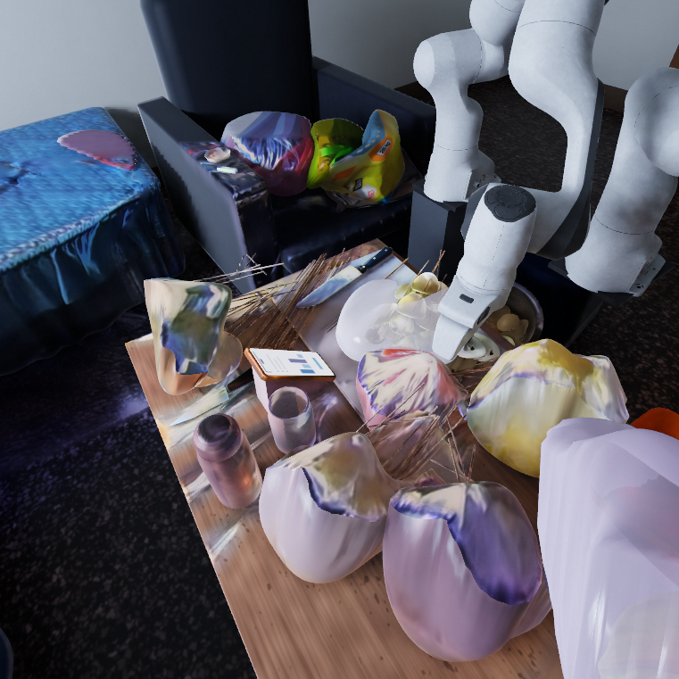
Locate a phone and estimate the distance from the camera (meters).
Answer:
[267,367], 0.744 meters

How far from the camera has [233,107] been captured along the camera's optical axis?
5.111 ft

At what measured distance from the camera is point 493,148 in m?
2.34

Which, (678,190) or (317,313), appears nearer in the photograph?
(317,313)

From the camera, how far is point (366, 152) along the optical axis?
1221 millimetres

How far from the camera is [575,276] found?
98.3 cm

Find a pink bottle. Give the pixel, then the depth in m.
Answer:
[222, 451], 0.590 m

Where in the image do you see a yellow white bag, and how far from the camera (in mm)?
[512, 435], 691 mm

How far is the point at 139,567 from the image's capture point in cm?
105.2

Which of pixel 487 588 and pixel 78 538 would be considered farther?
pixel 78 538

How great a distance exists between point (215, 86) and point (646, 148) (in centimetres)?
129.9

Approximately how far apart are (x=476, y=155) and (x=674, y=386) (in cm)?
87.5

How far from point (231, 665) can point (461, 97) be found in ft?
4.29

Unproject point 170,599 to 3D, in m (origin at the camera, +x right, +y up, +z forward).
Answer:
(-0.372, -0.570, 1.007)

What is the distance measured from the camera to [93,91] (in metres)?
1.82

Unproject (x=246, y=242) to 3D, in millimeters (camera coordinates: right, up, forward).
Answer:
(-253, 265, 1212)

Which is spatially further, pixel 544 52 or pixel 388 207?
pixel 388 207

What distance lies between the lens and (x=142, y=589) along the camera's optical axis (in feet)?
3.35

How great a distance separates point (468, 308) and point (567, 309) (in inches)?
30.67

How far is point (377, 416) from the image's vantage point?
2.329ft
